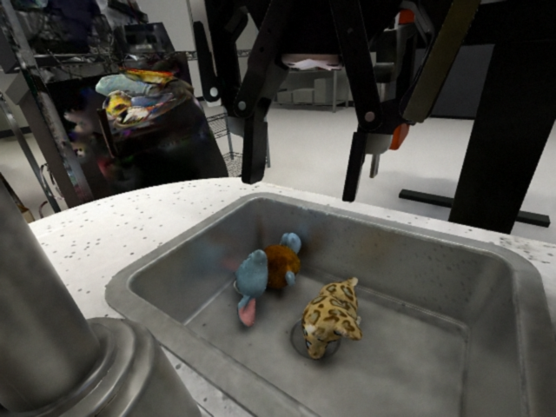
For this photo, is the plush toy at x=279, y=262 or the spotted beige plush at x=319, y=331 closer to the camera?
the spotted beige plush
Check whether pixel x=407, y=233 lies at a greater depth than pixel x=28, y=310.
yes
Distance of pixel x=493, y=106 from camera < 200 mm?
no
